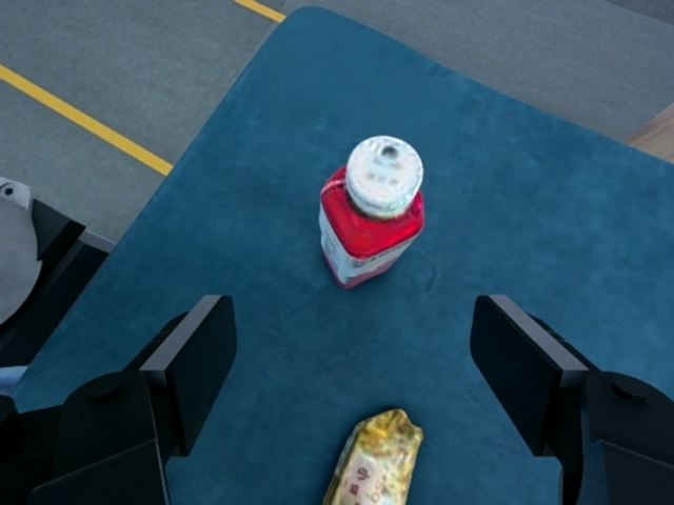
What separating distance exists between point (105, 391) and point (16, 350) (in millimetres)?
403

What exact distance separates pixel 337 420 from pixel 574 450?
0.277m

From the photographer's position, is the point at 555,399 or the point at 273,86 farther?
the point at 273,86

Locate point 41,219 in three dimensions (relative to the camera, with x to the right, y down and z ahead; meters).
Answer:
(-0.289, -0.032, 0.328)

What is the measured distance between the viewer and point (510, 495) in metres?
0.297

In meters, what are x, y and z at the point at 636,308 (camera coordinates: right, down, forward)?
(0.307, 0.058, 0.343)

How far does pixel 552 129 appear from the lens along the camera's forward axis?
39.5 cm

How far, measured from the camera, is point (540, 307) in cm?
34.1

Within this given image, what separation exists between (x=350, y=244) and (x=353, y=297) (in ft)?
0.477

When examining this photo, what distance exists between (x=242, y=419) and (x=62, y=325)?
0.647 ft

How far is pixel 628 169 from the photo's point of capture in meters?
0.385

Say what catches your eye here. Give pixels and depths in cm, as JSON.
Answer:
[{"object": "yellow gold snack pack", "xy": [378, 465], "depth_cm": 26.9}]

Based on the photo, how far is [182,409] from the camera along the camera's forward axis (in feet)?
0.225

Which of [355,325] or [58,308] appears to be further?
[58,308]

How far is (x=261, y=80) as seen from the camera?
15.82 inches

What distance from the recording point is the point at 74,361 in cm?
31.5

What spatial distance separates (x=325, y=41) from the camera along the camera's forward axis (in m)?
0.419

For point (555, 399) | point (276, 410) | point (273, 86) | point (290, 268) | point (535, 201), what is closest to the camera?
point (555, 399)
